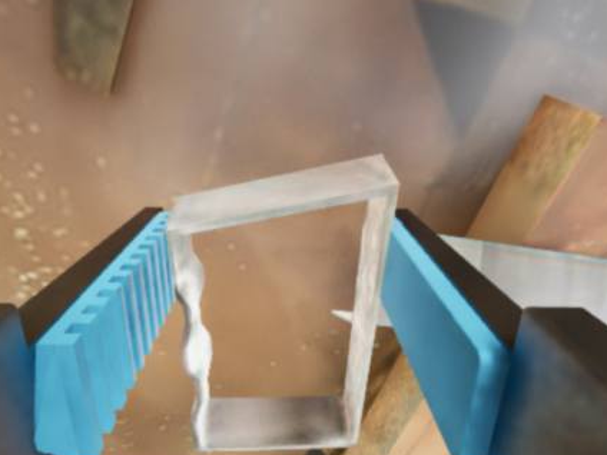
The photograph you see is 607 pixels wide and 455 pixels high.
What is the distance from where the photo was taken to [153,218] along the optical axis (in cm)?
8.0

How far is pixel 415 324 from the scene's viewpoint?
6.2 centimetres

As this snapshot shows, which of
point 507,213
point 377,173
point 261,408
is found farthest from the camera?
point 507,213

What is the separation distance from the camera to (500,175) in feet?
0.622

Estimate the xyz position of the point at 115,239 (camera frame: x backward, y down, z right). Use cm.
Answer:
(-6.8, 0.2, -3.2)

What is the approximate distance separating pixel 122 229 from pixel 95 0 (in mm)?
101

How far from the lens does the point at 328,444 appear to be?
4.28 inches

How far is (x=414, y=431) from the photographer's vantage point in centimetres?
22.7

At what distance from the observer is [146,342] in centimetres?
6.4

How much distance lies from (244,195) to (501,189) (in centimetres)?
14.4

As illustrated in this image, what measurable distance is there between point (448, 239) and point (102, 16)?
0.143 metres

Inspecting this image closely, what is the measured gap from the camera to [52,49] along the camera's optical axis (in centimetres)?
13.7

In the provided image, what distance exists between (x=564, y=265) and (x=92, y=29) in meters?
0.195

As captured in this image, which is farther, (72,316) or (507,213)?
(507,213)

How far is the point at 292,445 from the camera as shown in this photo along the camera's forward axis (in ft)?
0.355

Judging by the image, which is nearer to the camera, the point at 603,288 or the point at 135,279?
the point at 135,279

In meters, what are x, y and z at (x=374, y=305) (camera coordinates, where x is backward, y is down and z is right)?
(-0.086, 0.016, 0.014)

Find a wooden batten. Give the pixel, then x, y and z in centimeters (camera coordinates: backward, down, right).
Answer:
(540, 189), at (-16.6, -1.4, 9.1)
